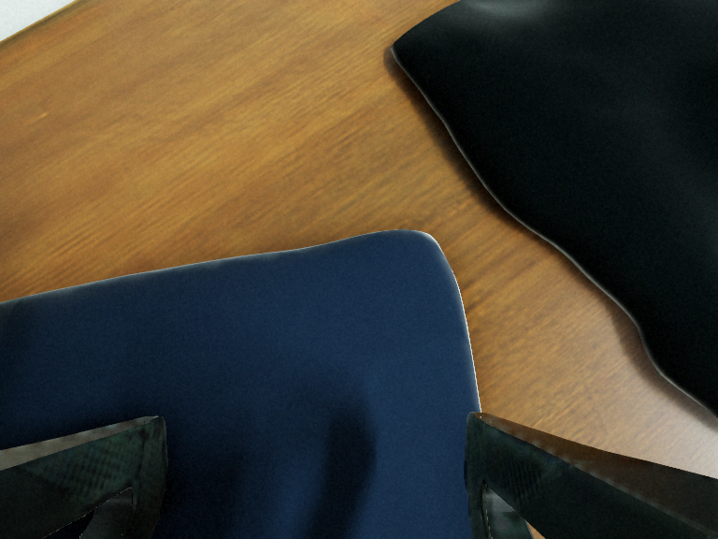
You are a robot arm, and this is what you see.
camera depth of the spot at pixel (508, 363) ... 15 cm
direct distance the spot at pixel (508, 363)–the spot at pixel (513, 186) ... 6 cm
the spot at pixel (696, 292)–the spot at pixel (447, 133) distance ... 10 cm
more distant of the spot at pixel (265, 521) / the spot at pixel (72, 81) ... The spot at pixel (72, 81)
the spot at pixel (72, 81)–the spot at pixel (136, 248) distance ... 10 cm
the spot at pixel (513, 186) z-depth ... 16 cm
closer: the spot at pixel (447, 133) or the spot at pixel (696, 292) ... The spot at pixel (696, 292)
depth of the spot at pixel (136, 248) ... 18 cm
